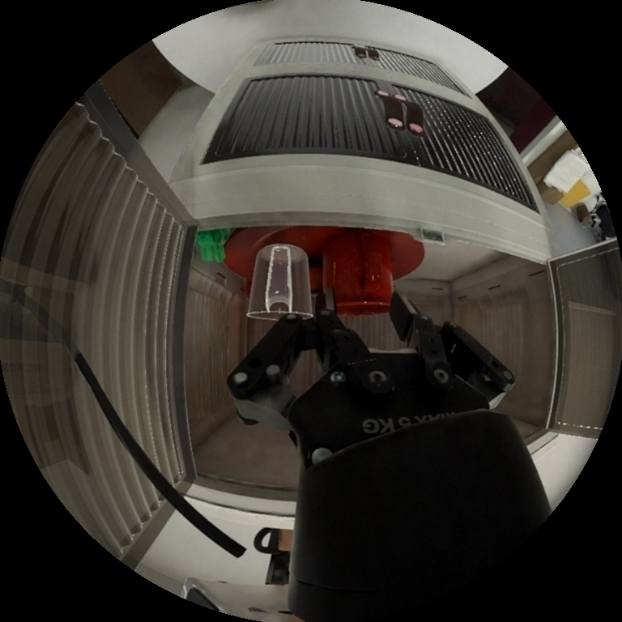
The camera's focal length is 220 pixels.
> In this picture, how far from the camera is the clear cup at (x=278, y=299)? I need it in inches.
8.8 in
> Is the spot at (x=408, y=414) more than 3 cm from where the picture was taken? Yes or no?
yes
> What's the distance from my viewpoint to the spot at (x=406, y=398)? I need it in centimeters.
7.0 cm
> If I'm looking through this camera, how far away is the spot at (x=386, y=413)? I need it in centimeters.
6.4 cm
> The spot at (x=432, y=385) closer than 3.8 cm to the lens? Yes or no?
no
